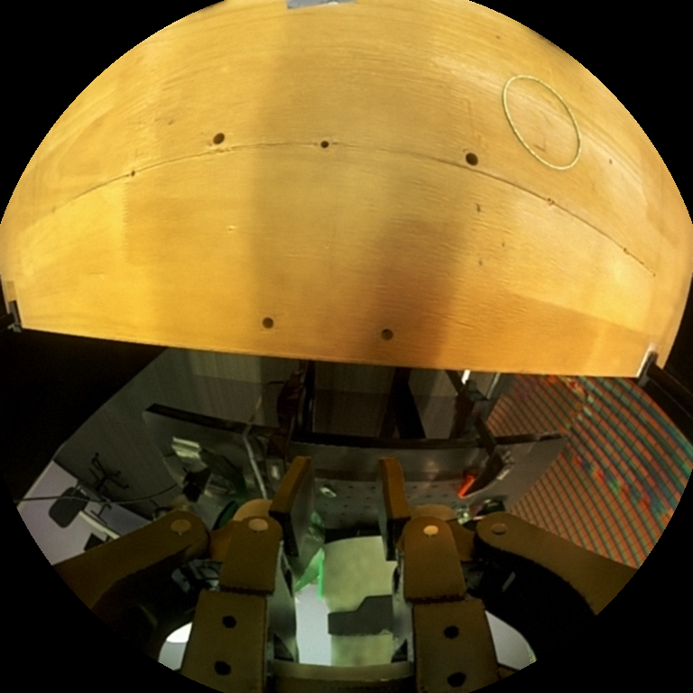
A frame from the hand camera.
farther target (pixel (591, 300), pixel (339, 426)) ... pixel (339, 426)
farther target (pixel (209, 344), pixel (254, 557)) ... pixel (209, 344)
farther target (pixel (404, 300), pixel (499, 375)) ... pixel (499, 375)
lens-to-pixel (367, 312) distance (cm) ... 16.2
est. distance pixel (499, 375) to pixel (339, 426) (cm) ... 92.7
